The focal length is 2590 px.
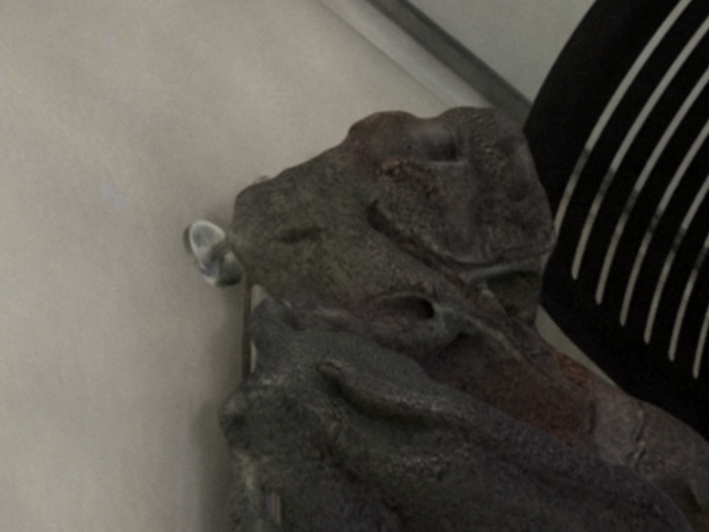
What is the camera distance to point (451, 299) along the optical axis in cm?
176.5

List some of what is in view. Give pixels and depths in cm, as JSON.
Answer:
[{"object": "wall fixture", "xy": [223, 262], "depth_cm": 185.7}, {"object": "black chair", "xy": [625, 7], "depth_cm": 209.9}]

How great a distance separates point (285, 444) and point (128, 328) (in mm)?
162

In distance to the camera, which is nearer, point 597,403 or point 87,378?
point 87,378

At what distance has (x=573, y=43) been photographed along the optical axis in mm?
2098

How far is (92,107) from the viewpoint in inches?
72.77

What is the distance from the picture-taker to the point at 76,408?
164.8 cm

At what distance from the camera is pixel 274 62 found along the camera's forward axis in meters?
2.086

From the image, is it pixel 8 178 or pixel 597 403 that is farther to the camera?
pixel 597 403

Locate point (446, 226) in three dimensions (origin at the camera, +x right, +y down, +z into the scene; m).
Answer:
(0.064, -0.028, 1.806)

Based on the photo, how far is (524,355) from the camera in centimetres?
182.2

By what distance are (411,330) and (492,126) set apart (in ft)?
0.603

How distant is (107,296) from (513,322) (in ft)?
1.021

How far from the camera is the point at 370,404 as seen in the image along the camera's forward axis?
5.413ft

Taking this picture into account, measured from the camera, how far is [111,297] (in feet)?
5.713

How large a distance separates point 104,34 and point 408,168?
27.3 cm

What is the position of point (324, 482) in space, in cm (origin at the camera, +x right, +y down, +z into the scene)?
(-1.9, 13.8, 164.9)
